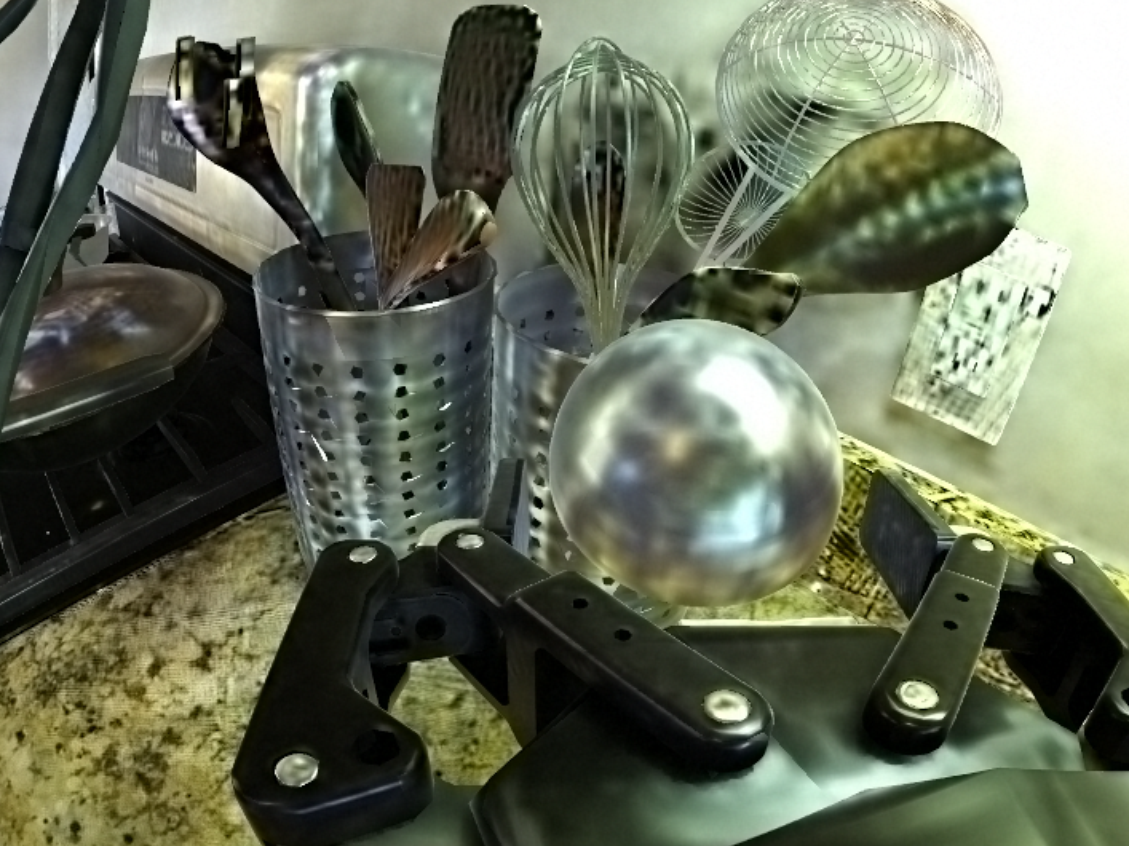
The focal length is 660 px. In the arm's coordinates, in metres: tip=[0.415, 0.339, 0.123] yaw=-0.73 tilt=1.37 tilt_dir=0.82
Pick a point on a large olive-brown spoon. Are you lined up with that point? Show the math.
Large olive-brown spoon: at (920, 189)
Going straight down, the gripper lands at: (611, 796)
Offset right in the picture ≈ 0.072 m
Offset up in the picture ≈ 0.064 m
Picture right, in the arm's axes = (cos(yaw), sin(yaw)) = (cos(-0.73), sin(-0.73)) = (0.745, -0.667)
Picture up, in the arm's axes = (-sin(yaw), cos(yaw)) = (0.667, 0.745)
Move = offset right · picture right + offset up · picture up = 0.072 · (0.745, -0.667) + 0.064 · (0.667, 0.745) = (0.096, 0.000) m
Target = tip + move = (0.415, 0.339) + (0.096, 0.000) = (0.511, 0.339) m
Distance to move = √(0.096² + 0.000²) = 0.096 m
Lined up (within 0.02 m)? 0.096 ≥ 0.02, so no
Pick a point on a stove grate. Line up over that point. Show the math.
Stove grate: at (208, 487)
Going straight down, the gripper lands at: (611, 796)
Offset right in the picture ≈ -0.267 m
Offset up in the picture ≈ 0.164 m
Picture right, in the arm's axes = (cos(yaw), sin(yaw)) = (cos(-0.73), sin(-0.73)) = (0.745, -0.667)
Picture up, in the arm's axes = (-sin(yaw), cos(yaw)) = (0.667, 0.745)
Move = offset right · picture right + offset up · picture up = -0.267 · (0.745, -0.667) + 0.164 · (0.667, 0.745) = (-0.090, 0.300) m
Target = tip + move = (0.415, 0.339) + (-0.090, 0.300) = (0.325, 0.639) m
Distance to move = √((-0.090)² + 0.300²) = 0.313 m
Lined up already (within 0.02 m)? 0.313 ≥ 0.02, so no
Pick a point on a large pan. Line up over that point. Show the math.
Large pan: at (138, 380)
Going straight down, the gripper lands at: (611, 796)
Offset right in the picture ≈ -0.261 m
Offset up in the picture ≈ 0.116 m
Picture right, in the arm's axes = (cos(yaw), sin(yaw)) = (cos(-0.73), sin(-0.73)) = (0.745, -0.667)
Picture up, in the arm's axes = (-sin(yaw), cos(yaw)) = (0.667, 0.745)
Move = offset right · picture right + offset up · picture up = -0.261 · (0.745, -0.667) + 0.116 · (0.667, 0.745) = (-0.117, 0.261) m
Target = tip + move = (0.415, 0.339) + (-0.117, 0.261) = (0.298, 0.600) m
Distance to move = √((-0.117)² + 0.261²) = 0.286 m
Lined up already (within 0.02 m)? 0.286 ≥ 0.02, so no
